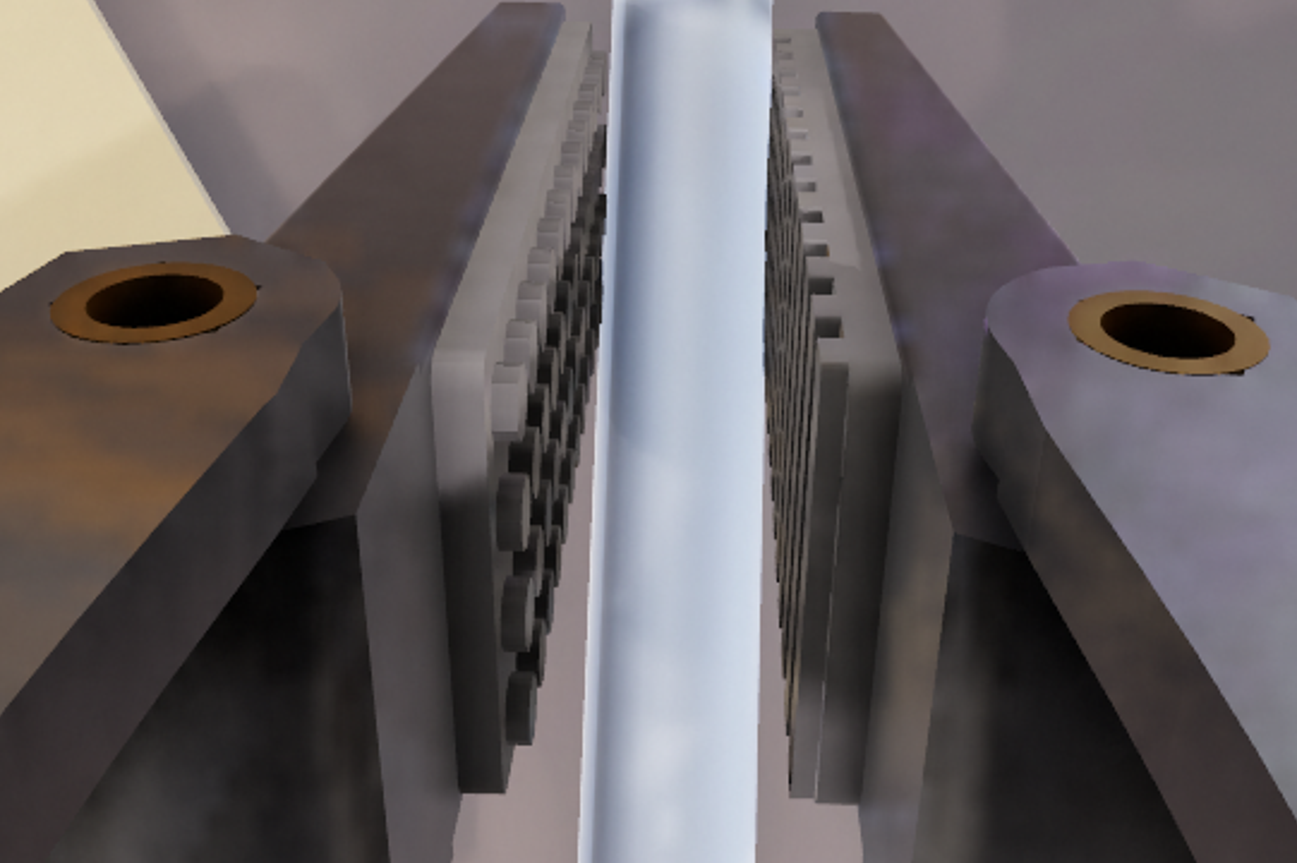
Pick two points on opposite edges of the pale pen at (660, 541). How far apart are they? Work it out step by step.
True span ≈ 1.2 cm
Edges: (592, 540), (762, 544)
Span in the image = sqrt((762 - 592)^2 + (544 - 540)^2) = 170 px
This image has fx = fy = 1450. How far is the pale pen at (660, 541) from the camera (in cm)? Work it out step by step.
Depth = focal length * true span / span in the image = 1450 * 1.2 / 170 = 10.2 cm
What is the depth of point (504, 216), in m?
0.067
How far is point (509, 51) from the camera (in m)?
0.089
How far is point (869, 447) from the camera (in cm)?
5.5
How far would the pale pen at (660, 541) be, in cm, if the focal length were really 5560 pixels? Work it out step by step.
Depth = focal length * true span / span in the image = 5560 * 1.2 / 170 = 39.2 cm
